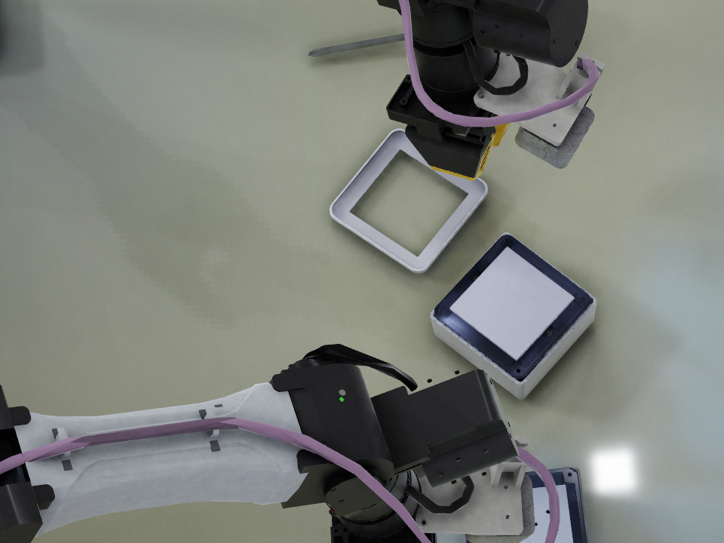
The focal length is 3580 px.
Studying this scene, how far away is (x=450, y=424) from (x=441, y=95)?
1.102ft

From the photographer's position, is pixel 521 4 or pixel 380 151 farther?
pixel 380 151

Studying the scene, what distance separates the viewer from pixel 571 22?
238.1 cm

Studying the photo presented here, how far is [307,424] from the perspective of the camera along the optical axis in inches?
84.68

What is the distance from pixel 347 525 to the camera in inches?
90.65

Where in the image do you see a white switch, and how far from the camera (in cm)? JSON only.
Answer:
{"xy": [491, 314], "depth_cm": 253.5}

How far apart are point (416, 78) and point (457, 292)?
0.946 ft

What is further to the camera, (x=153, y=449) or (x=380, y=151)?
(x=380, y=151)

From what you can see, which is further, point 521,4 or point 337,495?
point 521,4

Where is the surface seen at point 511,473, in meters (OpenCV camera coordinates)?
(0.097, 0.132, 2.331)

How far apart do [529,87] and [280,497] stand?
0.423 meters

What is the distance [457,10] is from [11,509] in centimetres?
53.8

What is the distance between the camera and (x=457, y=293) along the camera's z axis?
254.9cm

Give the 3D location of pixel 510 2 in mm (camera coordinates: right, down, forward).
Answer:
(97, -176, 2349)

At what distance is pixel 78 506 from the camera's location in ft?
6.858

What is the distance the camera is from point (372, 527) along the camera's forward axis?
7.509 feet

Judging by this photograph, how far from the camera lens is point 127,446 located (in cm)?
209.9

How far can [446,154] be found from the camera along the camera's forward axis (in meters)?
2.502
